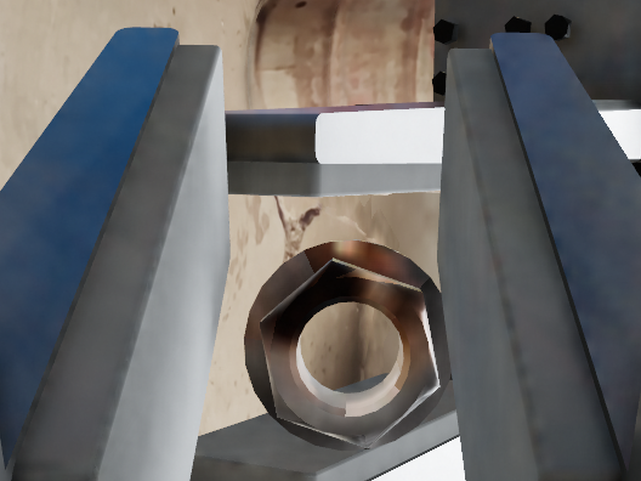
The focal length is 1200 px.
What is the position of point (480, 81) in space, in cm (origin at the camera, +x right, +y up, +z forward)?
(1.0, 1.0, 7.8)

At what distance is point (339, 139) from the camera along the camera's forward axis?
108 millimetres

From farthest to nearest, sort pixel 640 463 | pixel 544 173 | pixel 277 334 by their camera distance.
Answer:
pixel 277 334 → pixel 544 173 → pixel 640 463

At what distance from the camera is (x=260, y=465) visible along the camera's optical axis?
111mm

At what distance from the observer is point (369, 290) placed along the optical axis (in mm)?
90

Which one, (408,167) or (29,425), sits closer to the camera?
(29,425)

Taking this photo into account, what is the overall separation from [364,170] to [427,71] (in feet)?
4.768

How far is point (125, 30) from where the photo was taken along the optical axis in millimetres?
85

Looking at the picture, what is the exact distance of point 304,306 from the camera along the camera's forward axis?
0.090m

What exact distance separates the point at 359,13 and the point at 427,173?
151.2 centimetres

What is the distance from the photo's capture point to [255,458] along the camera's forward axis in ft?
0.372

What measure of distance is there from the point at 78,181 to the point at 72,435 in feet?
0.070

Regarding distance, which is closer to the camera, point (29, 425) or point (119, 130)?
point (29, 425)

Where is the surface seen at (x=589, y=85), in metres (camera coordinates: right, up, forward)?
(0.040, 0.023, 0.177)

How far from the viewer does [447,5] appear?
0.616 ft

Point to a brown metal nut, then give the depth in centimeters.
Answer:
(284, 365), 9.1 centimeters

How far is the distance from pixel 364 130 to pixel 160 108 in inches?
1.61

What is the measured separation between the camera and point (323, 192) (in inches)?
4.22
